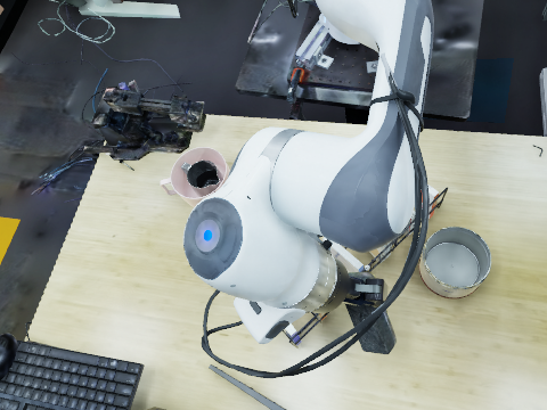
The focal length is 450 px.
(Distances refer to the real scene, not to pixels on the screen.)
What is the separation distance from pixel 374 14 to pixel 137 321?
2.515 feet

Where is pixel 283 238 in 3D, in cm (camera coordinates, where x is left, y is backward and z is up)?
(-0.9, -41.4, -3.1)

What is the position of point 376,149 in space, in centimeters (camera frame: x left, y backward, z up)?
(-8.5, -37.1, 4.5)

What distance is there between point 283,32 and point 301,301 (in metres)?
0.985

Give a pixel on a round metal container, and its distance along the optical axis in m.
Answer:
(455, 252), 0.851 m

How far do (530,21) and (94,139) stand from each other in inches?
81.20

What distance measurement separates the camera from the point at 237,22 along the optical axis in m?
2.321

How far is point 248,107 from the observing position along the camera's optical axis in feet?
6.810

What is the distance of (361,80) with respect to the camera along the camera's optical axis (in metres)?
1.137

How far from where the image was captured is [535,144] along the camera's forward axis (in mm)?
939

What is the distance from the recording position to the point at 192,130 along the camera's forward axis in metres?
1.042

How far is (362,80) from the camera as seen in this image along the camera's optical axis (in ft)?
3.728

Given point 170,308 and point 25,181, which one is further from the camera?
point 25,181

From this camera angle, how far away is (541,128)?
69.32 inches

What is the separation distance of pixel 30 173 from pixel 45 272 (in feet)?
1.734

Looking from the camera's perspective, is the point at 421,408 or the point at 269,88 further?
the point at 269,88

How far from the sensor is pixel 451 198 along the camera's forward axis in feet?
3.029
